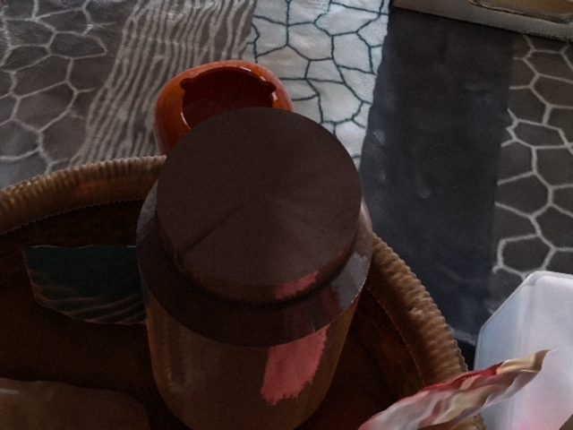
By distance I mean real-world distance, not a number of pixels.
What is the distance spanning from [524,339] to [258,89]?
0.841 feet

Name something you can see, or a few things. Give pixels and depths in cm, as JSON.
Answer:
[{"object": "brown jar", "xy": [282, 382], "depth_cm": 49.5}, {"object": "snack bag", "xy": [413, 414], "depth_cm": 43.6}]

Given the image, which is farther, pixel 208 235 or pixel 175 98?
pixel 175 98

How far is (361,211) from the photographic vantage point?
465mm

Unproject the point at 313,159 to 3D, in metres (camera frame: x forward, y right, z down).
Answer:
(0.446, 0.012, -0.024)

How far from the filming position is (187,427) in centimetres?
58.9

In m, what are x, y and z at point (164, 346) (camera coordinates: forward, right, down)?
(0.497, -0.058, 0.063)

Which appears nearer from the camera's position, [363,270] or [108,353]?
[363,270]

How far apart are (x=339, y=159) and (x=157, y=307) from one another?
4.10 inches

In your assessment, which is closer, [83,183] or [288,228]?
[288,228]

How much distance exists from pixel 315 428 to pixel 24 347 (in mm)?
176

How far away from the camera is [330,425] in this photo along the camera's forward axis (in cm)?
59.6

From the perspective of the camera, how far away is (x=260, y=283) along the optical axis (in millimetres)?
416

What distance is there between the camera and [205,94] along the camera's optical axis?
691 mm

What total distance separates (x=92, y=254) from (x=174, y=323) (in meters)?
0.104

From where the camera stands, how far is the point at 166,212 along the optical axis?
0.429 meters

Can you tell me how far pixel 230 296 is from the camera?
428 millimetres

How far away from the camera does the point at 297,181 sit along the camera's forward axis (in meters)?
0.440
